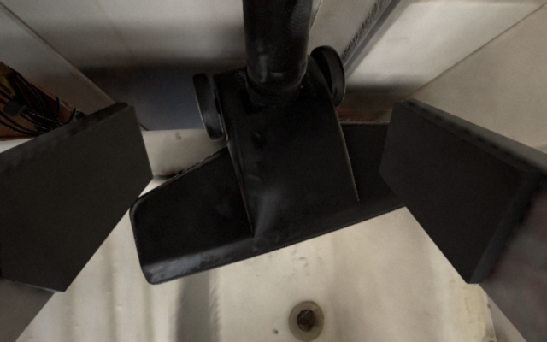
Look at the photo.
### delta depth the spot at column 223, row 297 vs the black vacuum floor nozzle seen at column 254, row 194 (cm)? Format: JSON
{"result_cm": 27.3}

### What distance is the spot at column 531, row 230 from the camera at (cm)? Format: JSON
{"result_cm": 4.5}

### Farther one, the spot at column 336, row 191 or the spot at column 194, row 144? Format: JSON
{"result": "spot at column 194, row 144"}

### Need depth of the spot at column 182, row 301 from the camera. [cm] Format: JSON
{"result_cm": 29.4}

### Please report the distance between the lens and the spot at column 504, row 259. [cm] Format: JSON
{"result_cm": 5.1}

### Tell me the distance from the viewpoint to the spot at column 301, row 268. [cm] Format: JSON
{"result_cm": 48.6}

